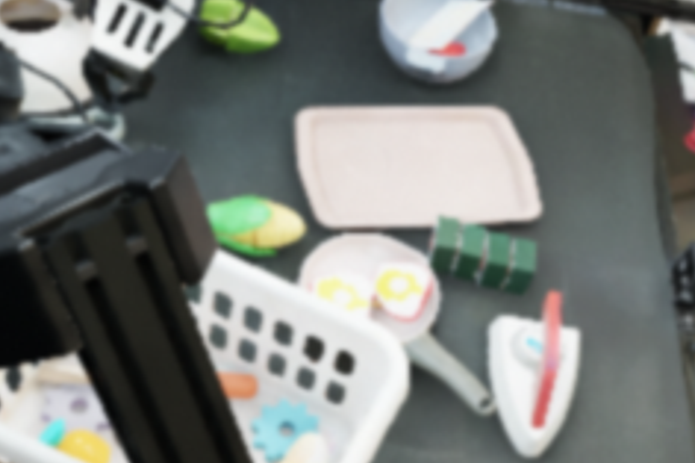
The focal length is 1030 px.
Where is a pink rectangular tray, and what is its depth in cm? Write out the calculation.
Position in the image: (404, 154)
Edge pixels: (297, 166), (532, 166)
Size in pixels = 532 − 297 = 235 px
Real size ≈ 22.8 cm
Distance = focal length × real size / size in pixels = 1030 × 22.8 / 235 = 99.9 cm
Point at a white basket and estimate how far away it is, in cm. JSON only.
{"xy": [325, 319], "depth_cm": 72.9}
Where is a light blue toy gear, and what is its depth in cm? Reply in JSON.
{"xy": [269, 443], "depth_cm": 76.3}
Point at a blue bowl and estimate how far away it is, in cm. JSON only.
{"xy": [396, 10], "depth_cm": 107.7}
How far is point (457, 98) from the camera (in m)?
1.062
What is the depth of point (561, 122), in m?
1.076
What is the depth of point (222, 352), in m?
0.789
